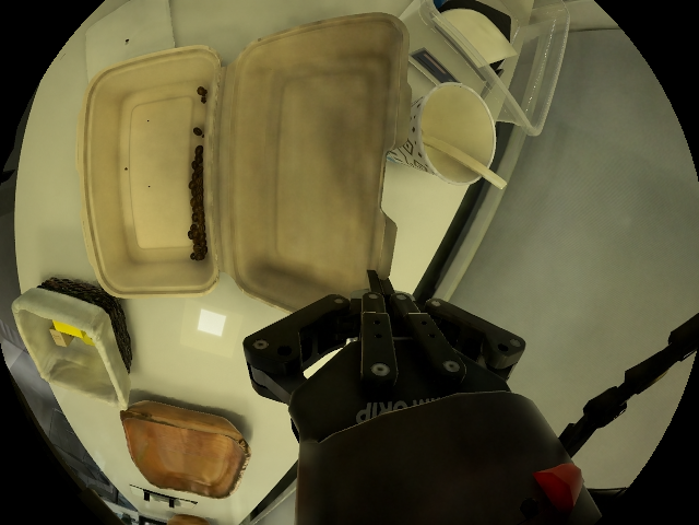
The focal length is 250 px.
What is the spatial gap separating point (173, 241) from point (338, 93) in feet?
0.733

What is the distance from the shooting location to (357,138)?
0.160 metres

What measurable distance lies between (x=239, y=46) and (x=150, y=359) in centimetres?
42.8

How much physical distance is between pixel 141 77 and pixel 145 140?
7.0 centimetres

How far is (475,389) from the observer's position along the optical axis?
2.83 inches

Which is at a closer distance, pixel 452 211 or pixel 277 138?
pixel 277 138

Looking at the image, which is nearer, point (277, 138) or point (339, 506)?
point (339, 506)

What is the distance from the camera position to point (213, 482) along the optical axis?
0.425 metres

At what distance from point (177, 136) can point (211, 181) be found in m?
0.080

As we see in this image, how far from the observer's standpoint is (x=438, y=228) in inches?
13.24

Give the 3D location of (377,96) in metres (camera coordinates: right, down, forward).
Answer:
(0.019, -0.116, 0.145)

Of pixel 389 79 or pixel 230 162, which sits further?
pixel 230 162

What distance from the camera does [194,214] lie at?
21.9 centimetres

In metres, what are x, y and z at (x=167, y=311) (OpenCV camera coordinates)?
(-0.235, 0.063, 0.255)

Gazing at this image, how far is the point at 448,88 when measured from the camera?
156 millimetres

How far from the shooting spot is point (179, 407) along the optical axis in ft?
1.038

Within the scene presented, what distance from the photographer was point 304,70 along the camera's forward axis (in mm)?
157
